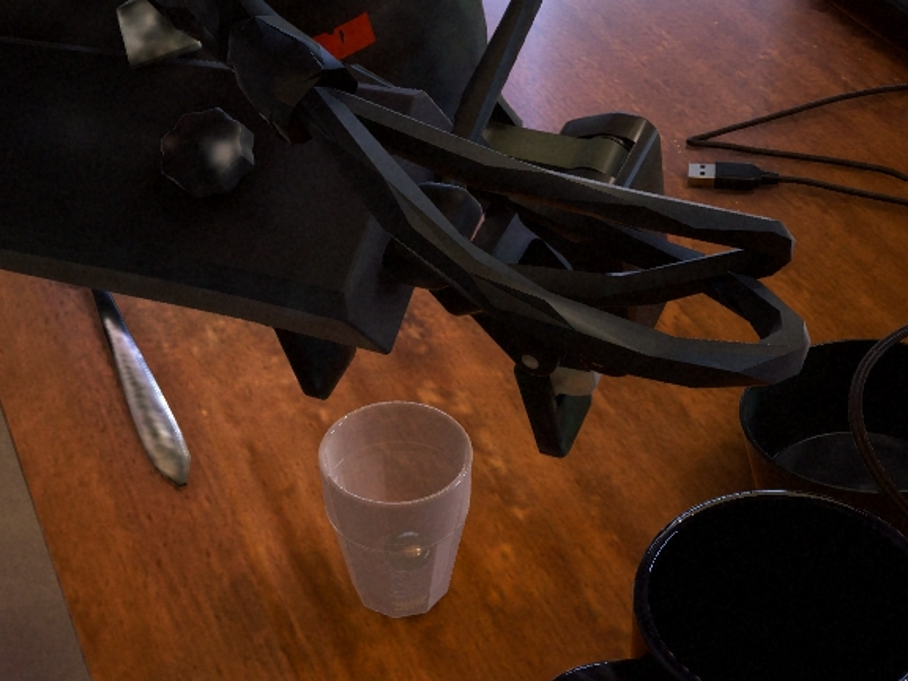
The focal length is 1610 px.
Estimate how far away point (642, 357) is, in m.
0.175
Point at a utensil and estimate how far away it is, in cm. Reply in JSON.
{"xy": [171, 442], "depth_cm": 62.9}
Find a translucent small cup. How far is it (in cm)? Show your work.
Location: (380, 453)
Opposite edges: (395, 402), (395, 617)
Size in pixels = 617 - 402 = 215 px
Actual size ~ 7.4 cm
Depth = focal length * actual size / size in pixels = 1610 * 7.4 / 215 = 55.4 cm
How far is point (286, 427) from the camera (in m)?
0.637
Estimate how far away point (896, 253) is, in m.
0.705
